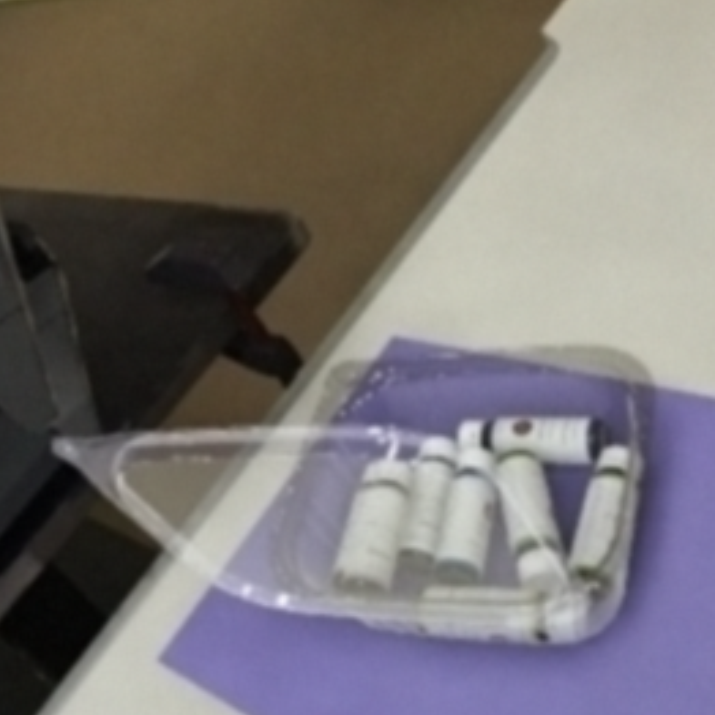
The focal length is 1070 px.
I want to know how far the spot at (x=80, y=607) is from the small bottle at pixel (x=582, y=448).
Options: 28.1 centimetres | 55.4 centimetres
55.4 centimetres
Could you estimate how far the small bottle at pixel (x=582, y=448) is from the camera?
Options: 98.6 centimetres | 300.1 centimetres | 172.0 centimetres | 56.6 centimetres
56.6 centimetres
camera to the clear plastic box at pixel (x=309, y=528) distance pls
Options: 92.7 centimetres | 61.5 centimetres | 139.9 centimetres | 40.7 centimetres
40.7 centimetres
